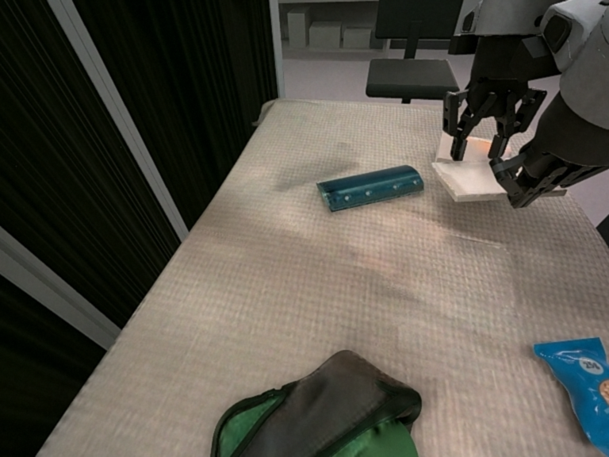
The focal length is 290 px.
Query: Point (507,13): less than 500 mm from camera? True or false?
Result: true
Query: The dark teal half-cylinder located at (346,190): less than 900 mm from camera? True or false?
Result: true
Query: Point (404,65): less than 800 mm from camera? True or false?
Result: false
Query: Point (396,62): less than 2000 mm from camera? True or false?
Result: true
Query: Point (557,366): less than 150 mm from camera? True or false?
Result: false
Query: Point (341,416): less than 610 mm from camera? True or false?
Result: true
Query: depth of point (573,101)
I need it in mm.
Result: 217 mm
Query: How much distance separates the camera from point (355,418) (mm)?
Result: 277 mm
